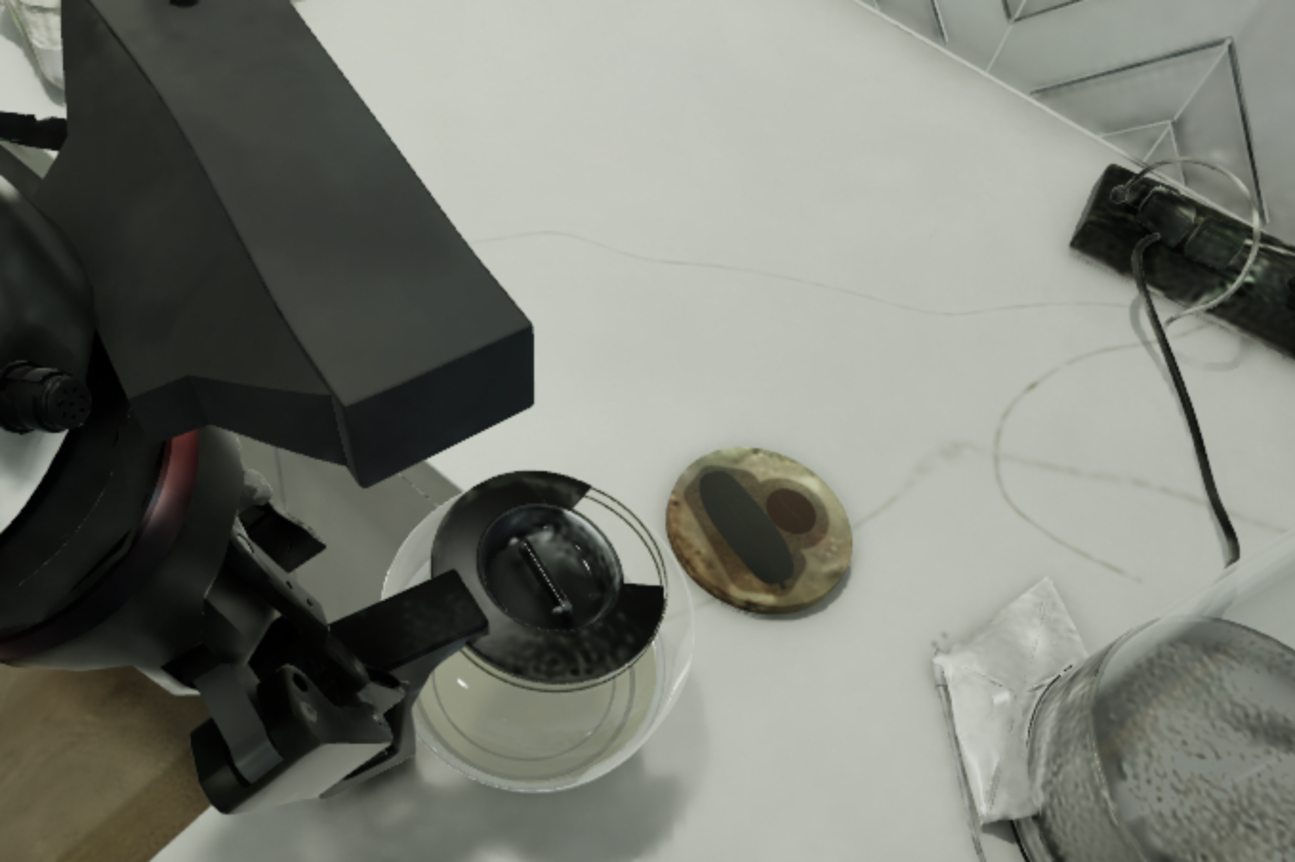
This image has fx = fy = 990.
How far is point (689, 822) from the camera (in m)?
0.427
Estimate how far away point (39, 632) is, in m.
0.187
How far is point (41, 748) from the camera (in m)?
1.260
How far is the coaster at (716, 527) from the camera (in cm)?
50.8
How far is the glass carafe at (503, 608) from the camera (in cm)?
38.5
